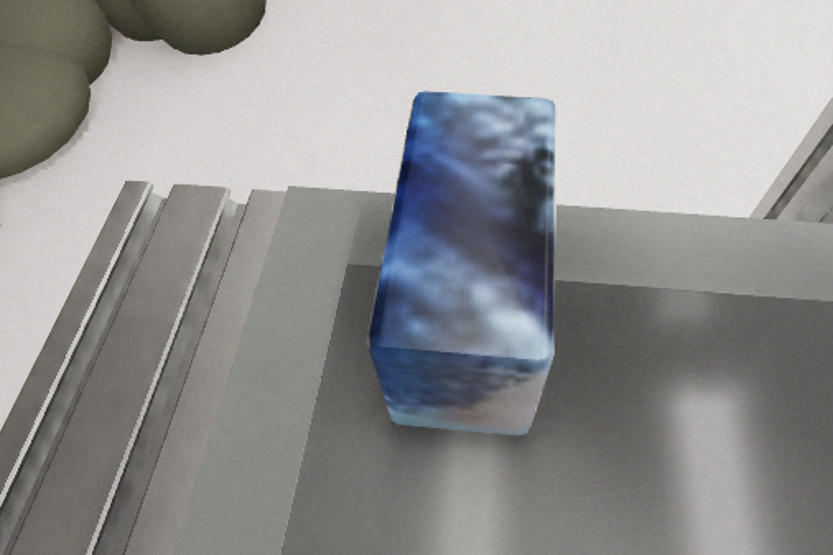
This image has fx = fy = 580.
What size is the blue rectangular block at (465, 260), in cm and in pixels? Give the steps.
Physical span ≈ 9.0 cm
Edges: (455, 429), (475, 94)
Apparent span = √((475 - 455)² + (429 - 94)²) = 336 px
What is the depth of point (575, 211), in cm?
20.3
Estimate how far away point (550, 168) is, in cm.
14.4
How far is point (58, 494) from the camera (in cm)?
16.0
